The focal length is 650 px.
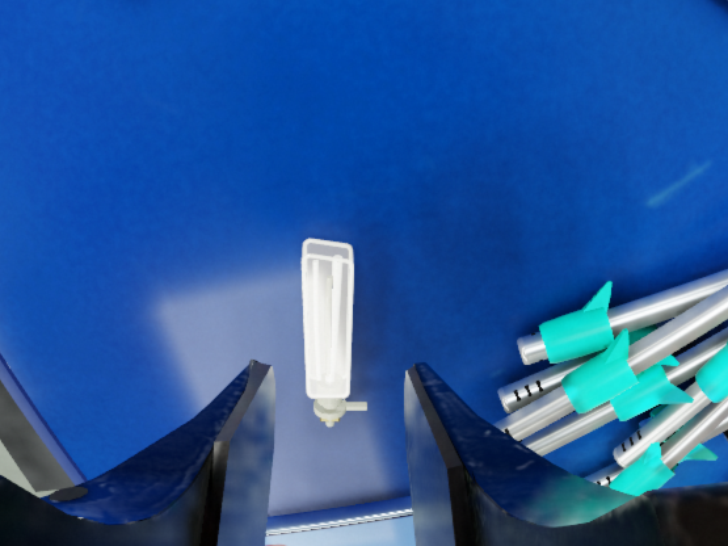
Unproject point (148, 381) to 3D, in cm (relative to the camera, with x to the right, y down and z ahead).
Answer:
(-7.0, 3.5, 20.2)

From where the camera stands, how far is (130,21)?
0.490 ft

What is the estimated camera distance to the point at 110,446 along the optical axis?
0.21m

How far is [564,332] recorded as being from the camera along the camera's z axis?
7.31 inches

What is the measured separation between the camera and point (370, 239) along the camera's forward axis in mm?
181

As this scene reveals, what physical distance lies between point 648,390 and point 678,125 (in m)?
0.08

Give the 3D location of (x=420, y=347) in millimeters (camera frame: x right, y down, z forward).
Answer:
(17, 23, 199)

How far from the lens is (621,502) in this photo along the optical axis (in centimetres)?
6.4

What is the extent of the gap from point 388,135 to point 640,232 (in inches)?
3.19

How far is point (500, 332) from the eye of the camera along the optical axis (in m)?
0.20

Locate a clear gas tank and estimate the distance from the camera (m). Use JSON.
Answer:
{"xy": [320, 320], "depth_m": 0.180}

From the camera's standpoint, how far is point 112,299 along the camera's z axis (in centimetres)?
18.7

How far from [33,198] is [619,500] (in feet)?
0.55

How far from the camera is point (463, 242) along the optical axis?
183mm

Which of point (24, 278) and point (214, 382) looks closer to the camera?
point (24, 278)

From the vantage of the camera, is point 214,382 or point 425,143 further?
point 214,382

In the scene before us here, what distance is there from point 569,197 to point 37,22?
0.15 metres
